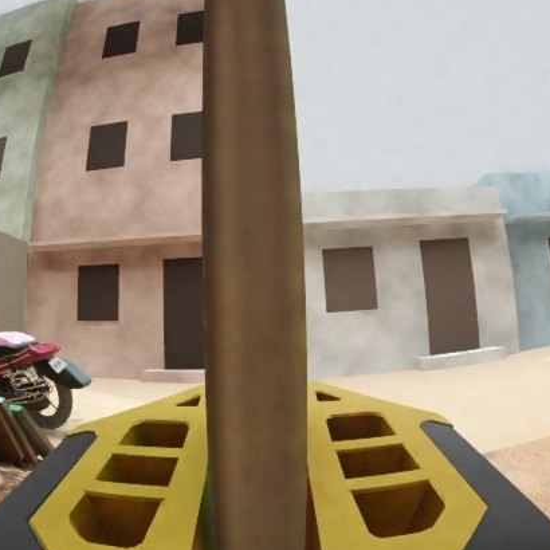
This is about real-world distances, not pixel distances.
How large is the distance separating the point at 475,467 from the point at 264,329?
0.118ft

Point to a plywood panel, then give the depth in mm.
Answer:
(244, 118), 48 mm

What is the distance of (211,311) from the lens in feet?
0.152

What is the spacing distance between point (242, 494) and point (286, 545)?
10 millimetres

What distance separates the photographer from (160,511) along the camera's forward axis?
0.042 metres

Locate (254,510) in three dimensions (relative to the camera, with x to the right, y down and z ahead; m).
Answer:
(-0.002, 0.030, 0.045)

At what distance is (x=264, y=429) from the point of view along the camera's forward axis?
0.150 ft

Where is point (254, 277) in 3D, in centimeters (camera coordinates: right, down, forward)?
(-0.2, 0.0, 4.7)

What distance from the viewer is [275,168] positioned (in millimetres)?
48

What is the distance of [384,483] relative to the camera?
47mm

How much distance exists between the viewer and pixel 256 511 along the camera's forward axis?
45 millimetres

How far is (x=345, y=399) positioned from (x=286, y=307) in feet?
0.126

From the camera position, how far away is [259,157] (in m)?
0.048

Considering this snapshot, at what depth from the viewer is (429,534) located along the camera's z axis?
3.6 cm

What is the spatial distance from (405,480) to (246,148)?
48mm
